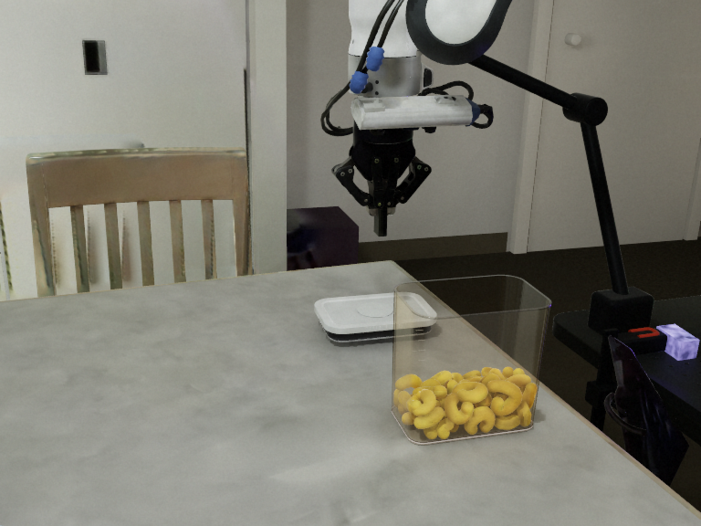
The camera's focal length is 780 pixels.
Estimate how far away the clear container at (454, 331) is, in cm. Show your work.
Real span: about 17.9 cm
Edges: (471, 276), (471, 439)
Span in pixels = 439 - 276 = 163 px
Depth = focal length * real span / span in pixels = 780 * 17.9 / 163 = 85.7 cm
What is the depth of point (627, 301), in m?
1.107
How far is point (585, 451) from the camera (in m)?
0.828
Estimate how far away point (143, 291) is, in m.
1.216
